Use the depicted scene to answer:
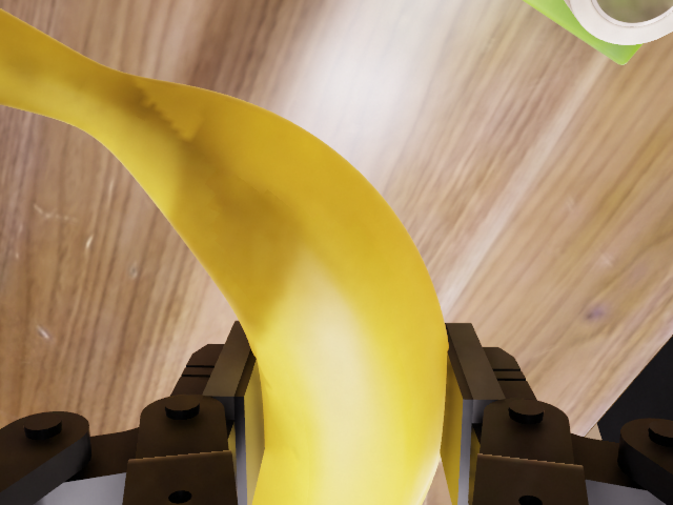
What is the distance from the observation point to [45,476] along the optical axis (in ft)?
0.332

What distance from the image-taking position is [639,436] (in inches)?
4.25

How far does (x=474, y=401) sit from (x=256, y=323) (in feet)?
0.117

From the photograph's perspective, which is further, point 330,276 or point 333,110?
point 333,110

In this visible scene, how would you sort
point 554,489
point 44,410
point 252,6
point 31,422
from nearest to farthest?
1. point 554,489
2. point 31,422
3. point 252,6
4. point 44,410

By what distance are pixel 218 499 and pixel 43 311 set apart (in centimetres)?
32.9

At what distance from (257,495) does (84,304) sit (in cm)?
25.2

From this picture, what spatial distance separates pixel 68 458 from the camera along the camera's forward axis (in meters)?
0.105

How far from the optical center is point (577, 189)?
1.116 ft

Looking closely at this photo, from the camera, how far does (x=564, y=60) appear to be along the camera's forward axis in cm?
30.8

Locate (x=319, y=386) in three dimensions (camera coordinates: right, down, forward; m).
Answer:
(-0.003, 0.021, 0.126)

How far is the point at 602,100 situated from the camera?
1.039 ft

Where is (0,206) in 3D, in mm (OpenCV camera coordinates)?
(-150, -20, 352)

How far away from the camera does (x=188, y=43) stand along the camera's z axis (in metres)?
0.307

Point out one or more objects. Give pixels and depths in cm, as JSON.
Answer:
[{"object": "yellow banana", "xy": [311, 261], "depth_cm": 11.6}]

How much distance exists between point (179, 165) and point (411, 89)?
0.215m

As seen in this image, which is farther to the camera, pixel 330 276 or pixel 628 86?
pixel 628 86

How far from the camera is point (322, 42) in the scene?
30.6 cm
